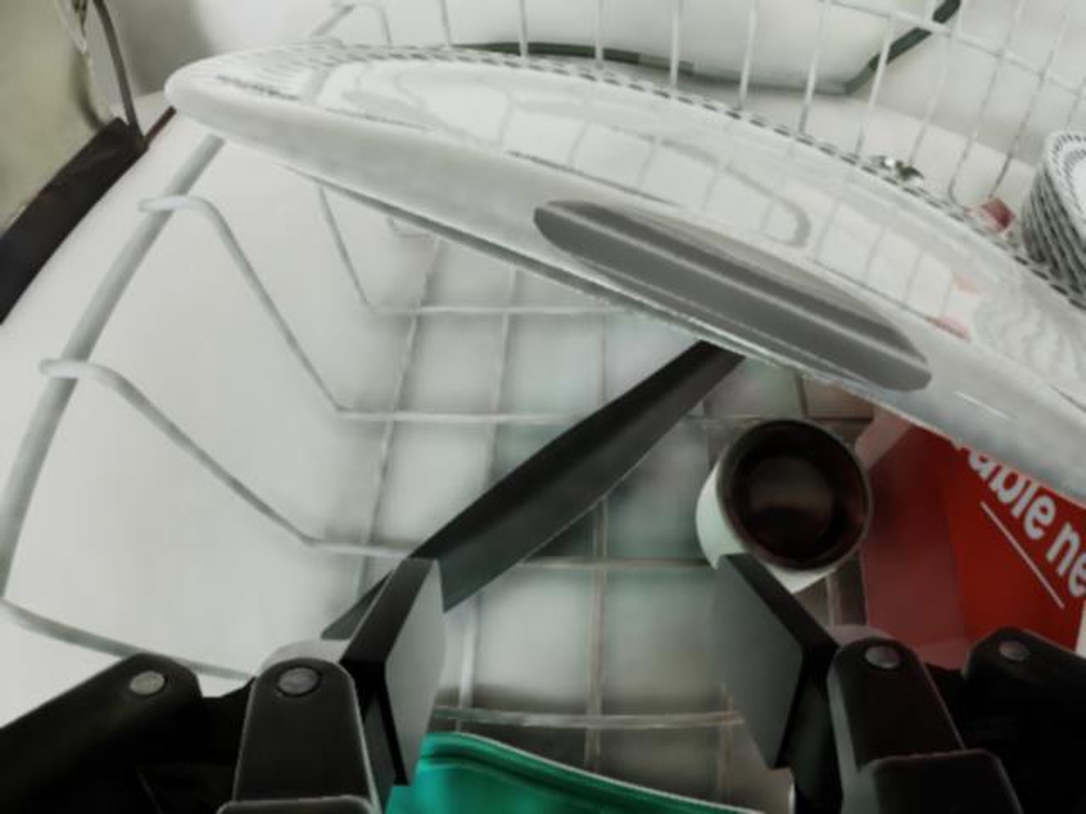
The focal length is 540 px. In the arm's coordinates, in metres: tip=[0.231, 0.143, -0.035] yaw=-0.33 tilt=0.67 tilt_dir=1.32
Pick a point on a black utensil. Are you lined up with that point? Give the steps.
Black utensil: at (516, 509)
Spot straight below the gripper: (576, 628)
Gap right in the image: about -0.016 m
Gap up in the image: about 0.031 m
Image right, in the arm's axes = (cos(yaw), sin(yaw)) = (cos(-0.33), sin(-0.33)) = (0.946, -0.324)
Image up, in the arm's axes = (-sin(yaw), cos(yaw)) = (0.324, 0.946)
Move = gap right * image right + gap up * image up = -0.016 * (0.946, -0.324) + 0.031 * (0.324, 0.946) = (-0.005, 0.035) m
Goal = tip + move = (0.231, 0.143) + (-0.005, 0.035) = (0.226, 0.178) m
Distance to move = sqrt((-0.005)^2 + 0.035^2) = 0.035 m
Lined up (within 0.02 m)? 0.035 >= 0.02, so no
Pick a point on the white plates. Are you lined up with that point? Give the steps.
White plates: at (715, 182)
Spot straight below the gripper: (576, 628)
Gap right in the image: about 0.029 m
Gap up in the image: about 0.066 m
Image right, in the arm's axes = (cos(yaw), sin(yaw)) = (cos(-0.33), sin(-0.33)) = (0.946, -0.324)
Image up, in the arm's axes = (-sin(yaw), cos(yaw)) = (0.324, 0.946)
Move = gap right * image right + gap up * image up = 0.029 * (0.946, -0.324) + 0.066 * (0.324, 0.946) = (0.049, 0.053) m
Goal = tip + move = (0.231, 0.143) + (0.049, 0.053) = (0.280, 0.196) m
Distance to move = sqrt(0.049^2 + 0.053^2) = 0.072 m
Lined up (within 0.02 m)? 0.072 >= 0.02, so no
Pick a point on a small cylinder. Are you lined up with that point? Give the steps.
Small cylinder: at (772, 468)
Spot straight below the gripper: (576, 628)
Gap right in the image: about 0.052 m
Gap up in the image: about 0.034 m
Image right, in the arm's axes = (cos(yaw), sin(yaw)) = (cos(-0.33), sin(-0.33)) = (0.946, -0.324)
Image up, in the arm's axes = (-sin(yaw), cos(yaw)) = (0.324, 0.946)
Move = gap right * image right + gap up * image up = 0.052 * (0.946, -0.324) + 0.034 * (0.324, 0.946) = (0.060, 0.015) m
Goal = tip + move = (0.231, 0.143) + (0.060, 0.015) = (0.291, 0.158) m
Distance to move = sqrt(0.060^2 + 0.015^2) = 0.062 m
Lined up (within 0.02 m)? 0.062 >= 0.02, so no
